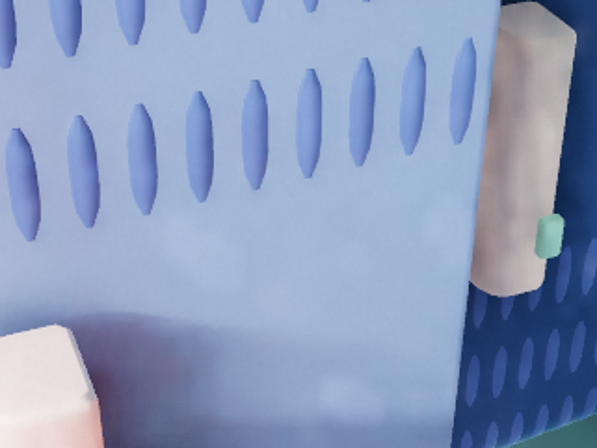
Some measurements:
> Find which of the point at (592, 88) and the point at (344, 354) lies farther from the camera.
The point at (592, 88).
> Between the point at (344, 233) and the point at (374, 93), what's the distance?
1.3 cm or so.
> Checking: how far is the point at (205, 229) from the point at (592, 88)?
Looks like 7.6 cm.
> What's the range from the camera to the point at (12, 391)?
Depth: 8.7 cm.
